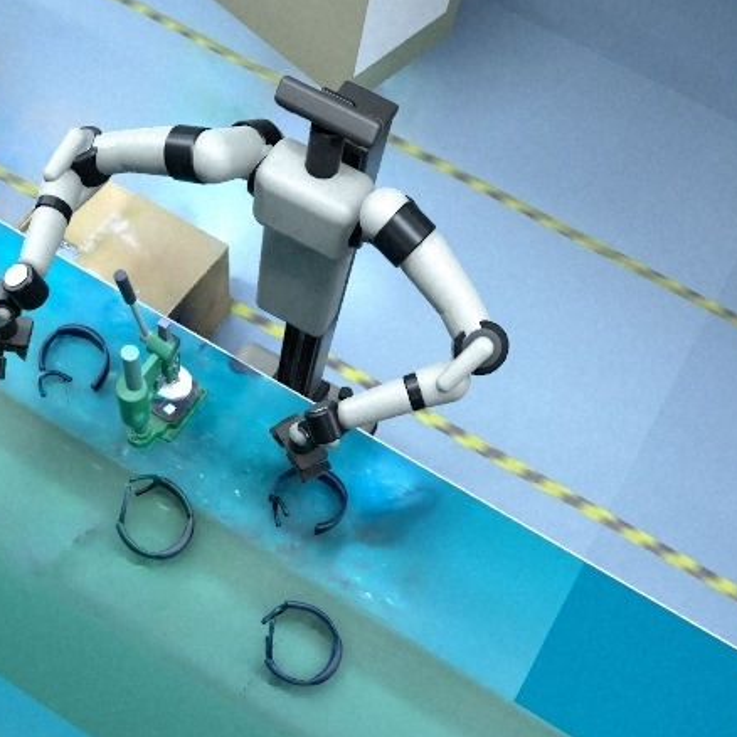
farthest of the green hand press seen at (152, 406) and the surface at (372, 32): the surface at (372, 32)
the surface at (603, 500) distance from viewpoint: 2.67 metres
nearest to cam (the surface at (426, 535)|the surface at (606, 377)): the surface at (426, 535)
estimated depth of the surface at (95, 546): 1.54 metres
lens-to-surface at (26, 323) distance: 1.52 metres
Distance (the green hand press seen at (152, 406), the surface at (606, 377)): 1.76 metres
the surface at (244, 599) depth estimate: 1.54 metres
